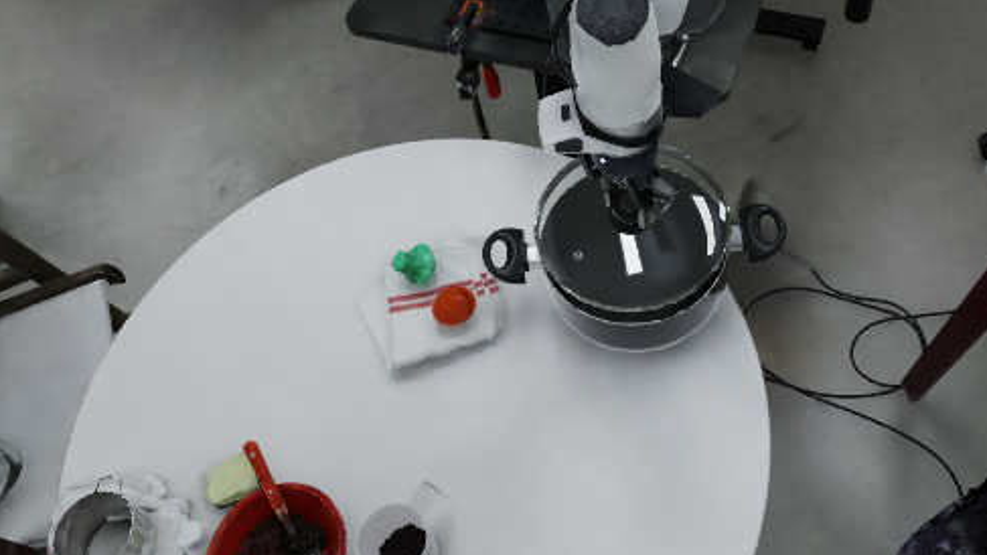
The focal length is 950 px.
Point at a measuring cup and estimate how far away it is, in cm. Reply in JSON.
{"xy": [375, 521], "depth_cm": 108.6}
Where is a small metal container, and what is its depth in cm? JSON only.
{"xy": [100, 545], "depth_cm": 115.5}
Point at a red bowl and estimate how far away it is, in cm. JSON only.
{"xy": [217, 553], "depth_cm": 109.7}
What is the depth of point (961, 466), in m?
1.85
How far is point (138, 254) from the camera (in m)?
2.32
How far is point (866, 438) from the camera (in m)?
1.90
